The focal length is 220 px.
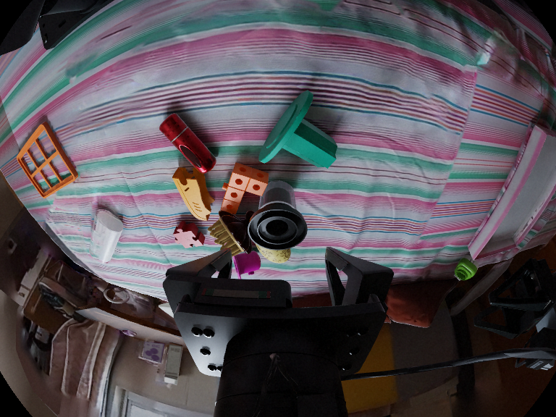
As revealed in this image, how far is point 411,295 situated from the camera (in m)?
0.41

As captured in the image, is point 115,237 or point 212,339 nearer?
point 212,339

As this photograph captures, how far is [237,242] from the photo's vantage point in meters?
0.26

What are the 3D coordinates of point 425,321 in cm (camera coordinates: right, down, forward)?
(33.3, 25.4, 37.9)

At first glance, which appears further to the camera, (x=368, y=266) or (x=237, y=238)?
(x=237, y=238)

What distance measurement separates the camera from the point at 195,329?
90 mm

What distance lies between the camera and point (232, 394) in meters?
0.06

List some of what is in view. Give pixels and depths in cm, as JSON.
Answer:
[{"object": "black gray container", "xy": [279, 206], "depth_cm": 20.8}, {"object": "rust brown cloth", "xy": [423, 295], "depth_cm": 41.1}, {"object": "shallow box lid", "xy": [525, 203], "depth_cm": 25.8}, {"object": "orange linking cubes", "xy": [232, 195], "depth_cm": 25.5}, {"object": "teal flanged tube", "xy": [292, 129], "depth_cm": 17.2}]

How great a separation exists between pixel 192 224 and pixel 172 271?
21.1cm

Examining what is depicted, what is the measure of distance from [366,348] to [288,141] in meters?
0.16

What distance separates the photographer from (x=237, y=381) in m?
0.07

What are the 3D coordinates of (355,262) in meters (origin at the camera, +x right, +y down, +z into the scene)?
(0.050, 0.035, 0.133)

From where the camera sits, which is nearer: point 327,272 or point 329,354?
point 329,354

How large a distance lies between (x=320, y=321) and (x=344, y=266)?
0.06 m

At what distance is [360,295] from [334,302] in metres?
0.05

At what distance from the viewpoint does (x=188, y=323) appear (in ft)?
0.30

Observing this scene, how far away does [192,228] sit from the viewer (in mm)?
307

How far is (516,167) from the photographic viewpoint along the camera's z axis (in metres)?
0.20
